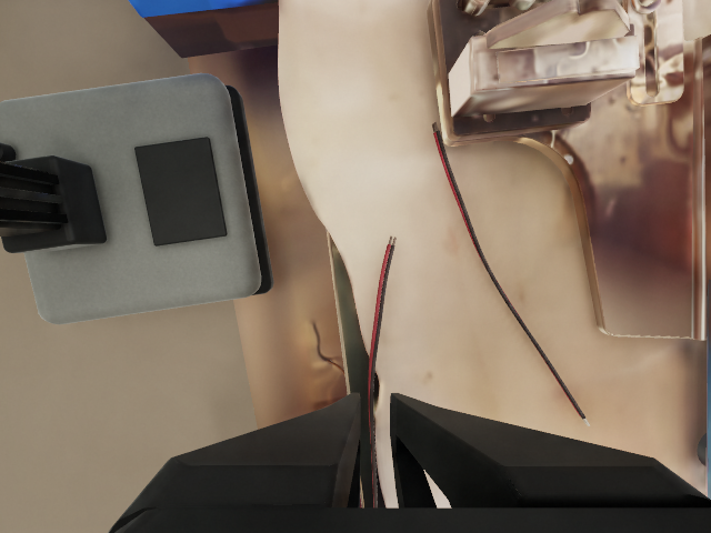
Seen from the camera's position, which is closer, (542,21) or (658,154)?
(542,21)

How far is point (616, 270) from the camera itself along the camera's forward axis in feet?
0.418

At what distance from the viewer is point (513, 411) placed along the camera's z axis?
137 mm

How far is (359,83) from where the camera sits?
12.3cm

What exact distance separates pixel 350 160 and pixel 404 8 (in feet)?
0.197

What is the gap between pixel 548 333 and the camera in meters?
0.134

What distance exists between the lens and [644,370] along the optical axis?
0.137 meters

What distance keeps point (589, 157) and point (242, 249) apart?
63.8 centimetres

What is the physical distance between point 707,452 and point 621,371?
0.045 meters

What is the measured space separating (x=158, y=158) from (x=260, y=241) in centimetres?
25.8

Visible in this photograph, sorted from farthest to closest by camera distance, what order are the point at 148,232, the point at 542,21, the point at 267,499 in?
1. the point at 148,232
2. the point at 542,21
3. the point at 267,499

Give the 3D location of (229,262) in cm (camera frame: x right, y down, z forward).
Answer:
(-26.2, -0.8, 66.3)

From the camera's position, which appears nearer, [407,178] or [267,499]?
[267,499]

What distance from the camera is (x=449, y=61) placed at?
0.110 meters

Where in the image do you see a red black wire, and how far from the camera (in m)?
(578,410), 0.135 m

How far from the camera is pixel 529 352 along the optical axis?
0.135 meters

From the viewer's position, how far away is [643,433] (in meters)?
0.139

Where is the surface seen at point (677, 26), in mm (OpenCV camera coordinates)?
(117, -88, 116)
